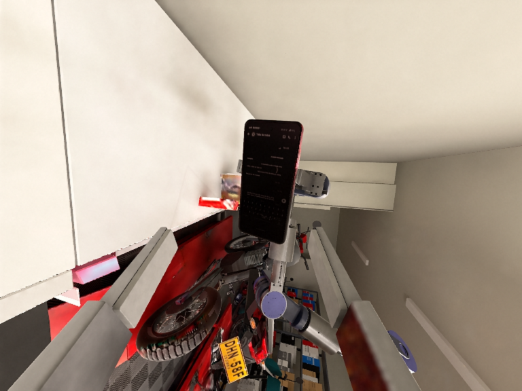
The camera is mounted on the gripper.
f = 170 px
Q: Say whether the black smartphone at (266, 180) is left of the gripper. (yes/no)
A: No
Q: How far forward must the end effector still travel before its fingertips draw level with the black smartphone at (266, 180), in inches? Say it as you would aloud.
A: Five inches
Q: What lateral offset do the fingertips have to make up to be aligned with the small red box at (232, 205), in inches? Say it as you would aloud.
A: Left: two inches
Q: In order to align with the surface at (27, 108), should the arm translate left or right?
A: Left
